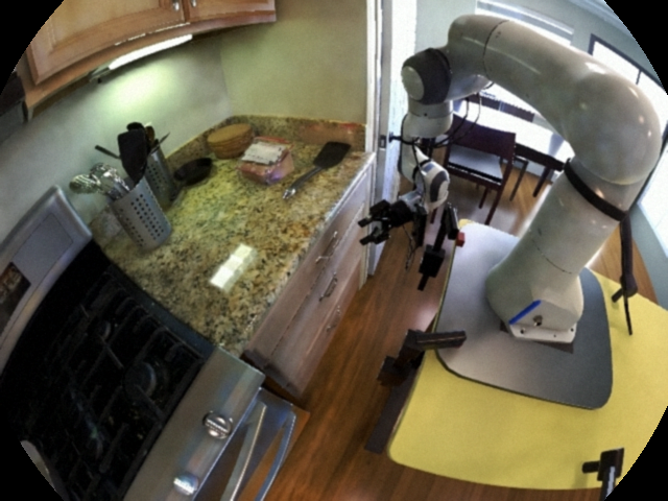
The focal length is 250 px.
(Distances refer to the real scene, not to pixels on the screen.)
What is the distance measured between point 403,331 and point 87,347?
4.564 ft

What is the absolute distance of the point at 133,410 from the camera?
0.311 metres

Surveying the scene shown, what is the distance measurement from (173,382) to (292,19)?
1.022 m

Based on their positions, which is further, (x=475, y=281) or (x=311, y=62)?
(x=311, y=62)

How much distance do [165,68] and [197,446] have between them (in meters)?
1.038

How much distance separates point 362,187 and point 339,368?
0.898 m

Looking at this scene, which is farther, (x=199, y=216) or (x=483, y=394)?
(x=199, y=216)

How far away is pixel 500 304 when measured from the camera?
0.349 metres

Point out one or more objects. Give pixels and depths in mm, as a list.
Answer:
- clear plastic package (258, 160): 688 mm
- black stove (184, 383): 326 mm
- dining chair (460, 162): 1511 mm
- steel utensil holder (126, 212): 456 mm
- stove knob (219, 430): 274 mm

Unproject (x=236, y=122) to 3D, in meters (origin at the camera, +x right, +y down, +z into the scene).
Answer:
(-0.427, -0.560, 0.958)

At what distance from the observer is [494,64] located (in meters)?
0.221

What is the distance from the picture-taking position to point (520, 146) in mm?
1328

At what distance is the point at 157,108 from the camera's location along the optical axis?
621 millimetres

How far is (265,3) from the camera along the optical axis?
48.5cm

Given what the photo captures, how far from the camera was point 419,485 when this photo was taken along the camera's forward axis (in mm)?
765

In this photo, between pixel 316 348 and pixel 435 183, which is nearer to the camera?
pixel 435 183

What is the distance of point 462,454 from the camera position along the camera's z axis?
232mm

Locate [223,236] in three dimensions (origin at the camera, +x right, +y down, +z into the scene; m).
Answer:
(-0.269, -0.034, 0.581)
